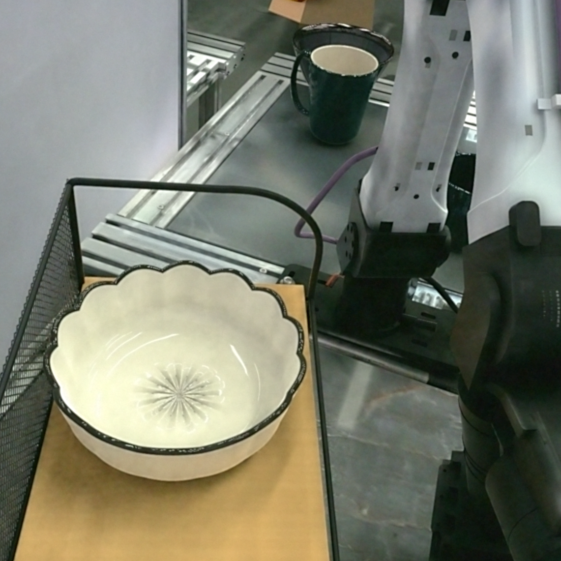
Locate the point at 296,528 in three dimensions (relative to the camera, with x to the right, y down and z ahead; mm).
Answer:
(8, 128, 372)

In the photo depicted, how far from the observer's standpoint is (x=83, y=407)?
1.319 ft

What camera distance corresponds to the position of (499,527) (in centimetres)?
42.0

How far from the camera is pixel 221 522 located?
0.37 meters

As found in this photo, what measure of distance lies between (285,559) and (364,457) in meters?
0.26

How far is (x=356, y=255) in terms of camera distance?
610 mm

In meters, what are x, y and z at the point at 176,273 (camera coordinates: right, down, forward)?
(-0.064, -0.005, 0.445)

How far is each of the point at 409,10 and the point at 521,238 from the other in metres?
0.23

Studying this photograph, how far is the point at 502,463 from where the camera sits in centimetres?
35.0

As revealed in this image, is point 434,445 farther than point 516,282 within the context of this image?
Yes

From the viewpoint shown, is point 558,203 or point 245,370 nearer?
point 558,203

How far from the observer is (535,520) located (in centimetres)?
32.1

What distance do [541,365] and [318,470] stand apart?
0.14 metres

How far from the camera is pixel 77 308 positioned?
0.41 meters

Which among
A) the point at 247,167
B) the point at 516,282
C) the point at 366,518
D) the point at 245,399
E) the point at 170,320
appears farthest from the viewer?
the point at 247,167

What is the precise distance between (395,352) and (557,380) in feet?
1.07

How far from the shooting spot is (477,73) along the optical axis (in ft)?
1.24
